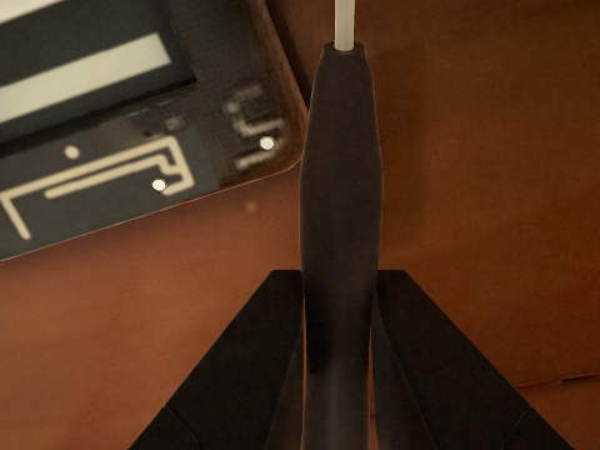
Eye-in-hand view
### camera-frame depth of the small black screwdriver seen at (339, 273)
Roughly 108 mm.

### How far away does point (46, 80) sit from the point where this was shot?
Roughly 155 mm.

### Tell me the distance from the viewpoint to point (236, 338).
Roughly 101 mm.

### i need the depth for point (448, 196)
Roughly 171 mm.

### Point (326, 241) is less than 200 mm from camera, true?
Yes.

